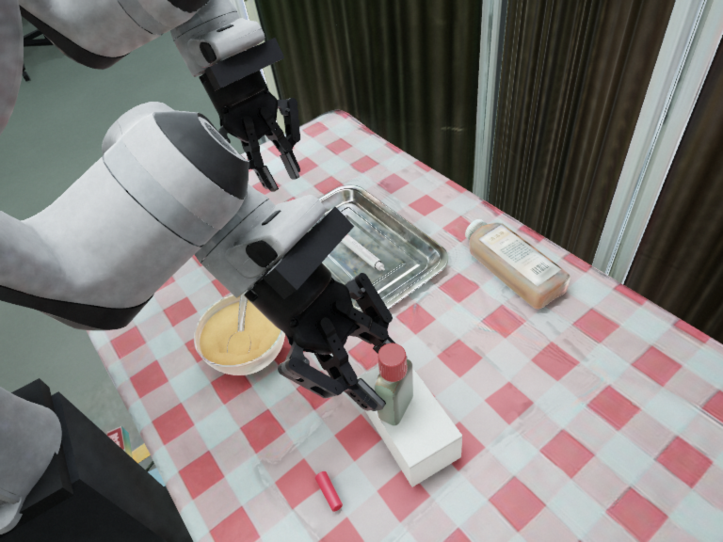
Between the spot at pixel <21, 241> and the bowl at <264, 358>, the more distant from the lens is the bowl at <264, 358>.
Relative to the camera, the spot at pixel <109, 226> sits at a depth of 348 millimetres.
Checking the brown bottle at <515, 272> against the white box at <420, 456>, the one with less depth is the white box.
